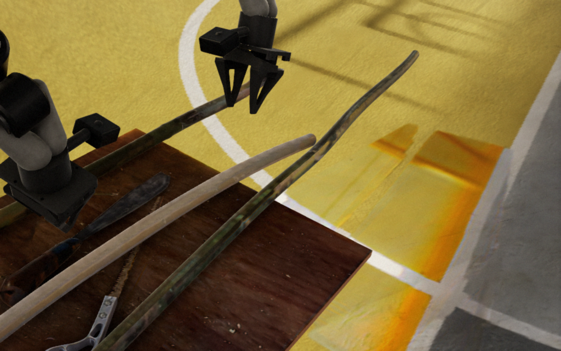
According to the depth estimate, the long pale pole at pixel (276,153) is 1181 millimetres from the camera.
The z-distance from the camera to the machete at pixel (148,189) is 1053 millimetres.
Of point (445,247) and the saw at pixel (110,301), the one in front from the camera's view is the saw at pixel (110,301).
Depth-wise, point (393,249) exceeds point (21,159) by 1418 millimetres.
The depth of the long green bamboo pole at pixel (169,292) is 849 millimetres.
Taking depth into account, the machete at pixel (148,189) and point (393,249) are 1229 millimetres apart.
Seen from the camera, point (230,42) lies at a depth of 897 millimetres.
